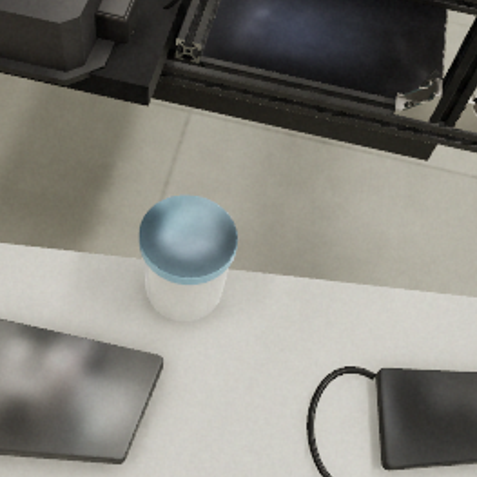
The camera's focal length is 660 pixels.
Question: Estimate the actual length of the tub at (182, 262).
Answer: about 8.6 cm

Question: Before I do anything, I need to know how wide the tub at (182, 262) is.
Answer: about 5.5 cm

Question: What's the camera depth reading for the tub at (182, 262)?
Answer: about 40.0 cm

Question: How far is it from the tub at (182, 262) over to the hub at (467, 407)?
Answer: about 20.9 cm

Question: The hub at (467, 407) — depth?
Answer: about 43.0 cm

